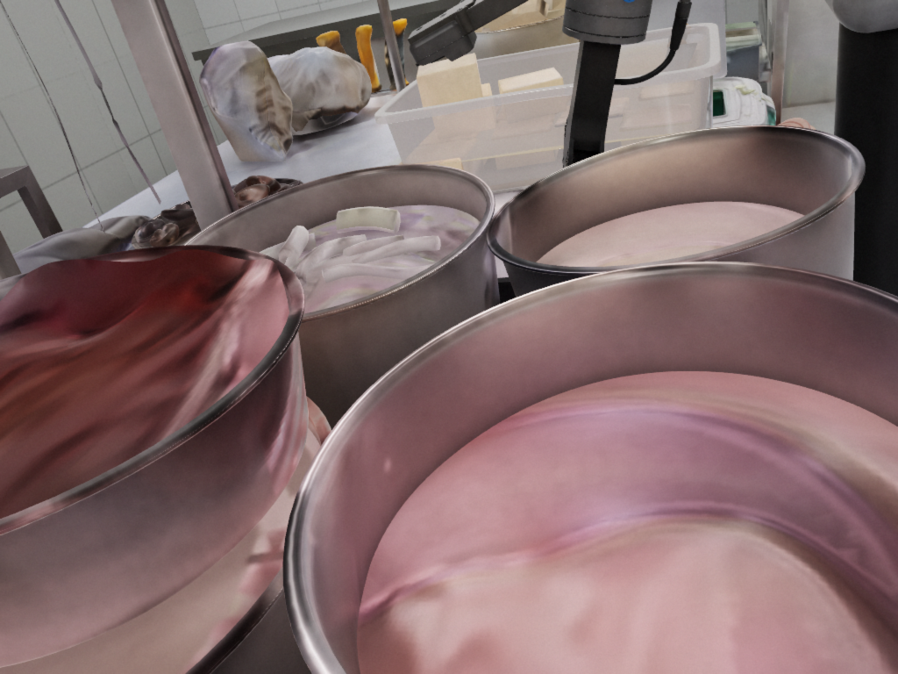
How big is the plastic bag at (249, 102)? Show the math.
Actual size ≈ 21.7 cm
Edges: (217, 46), (282, 161)
Size in pixels = sqrt((282 - 217)^2 + (161 - 46)^2) = 132 px
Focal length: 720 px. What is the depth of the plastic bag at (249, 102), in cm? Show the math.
Depth = focal length * actual size / size in pixels = 720 * 21.7 / 132 = 118.4 cm
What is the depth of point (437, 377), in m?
0.287
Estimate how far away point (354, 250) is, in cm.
44.5
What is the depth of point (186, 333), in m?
0.279
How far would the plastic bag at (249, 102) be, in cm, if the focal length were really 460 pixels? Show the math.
Depth = focal length * actual size / size in pixels = 460 * 21.7 / 132 = 75.6 cm
